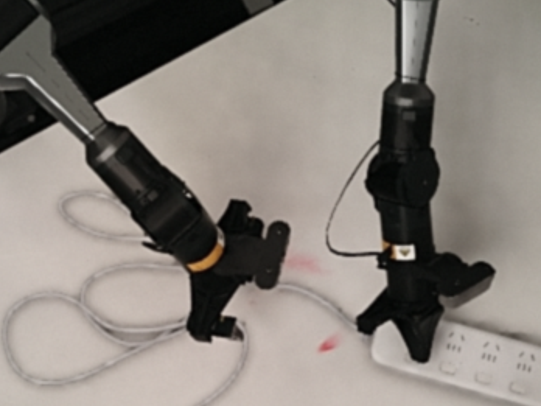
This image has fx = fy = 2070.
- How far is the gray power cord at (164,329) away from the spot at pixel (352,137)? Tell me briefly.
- Best guess: 33 centimetres.
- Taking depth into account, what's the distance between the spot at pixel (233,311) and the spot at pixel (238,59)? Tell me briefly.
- About 32 centimetres.
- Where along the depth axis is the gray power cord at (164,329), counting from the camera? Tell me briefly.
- About 244 centimetres from the camera.
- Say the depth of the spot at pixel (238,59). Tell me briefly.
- Approximately 256 centimetres.
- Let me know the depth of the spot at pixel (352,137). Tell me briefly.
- 253 centimetres.
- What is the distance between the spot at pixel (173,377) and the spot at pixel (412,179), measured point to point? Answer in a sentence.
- It comes to 39 centimetres.
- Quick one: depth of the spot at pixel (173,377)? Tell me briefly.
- Somewhere near 243 centimetres.
